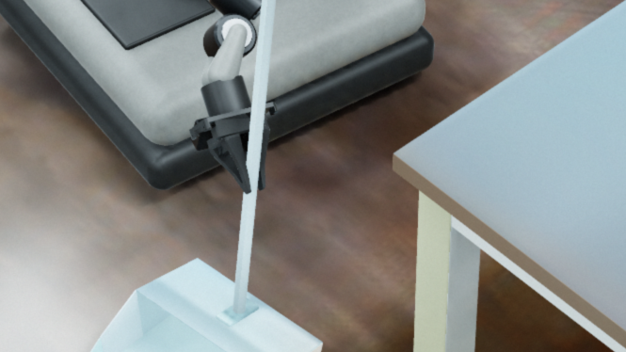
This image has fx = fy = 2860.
Operator: Give me the depth of the white long-handled dustpan at column 206, row 309. I need it in m. Number only.
Robot: 3.79
Operator: Check whether the distance from the camera to the spot at column 224, row 53 exceeds 5.1 m.
Robot: no
Operator: How far away from the viewer does the spot at column 246, row 228 sit (m)? Number only.
Robot: 3.69
Operator: What depth would a depth sensor at the camera report for the spot at column 548, row 200 (m)? Number only.
Robot: 3.00
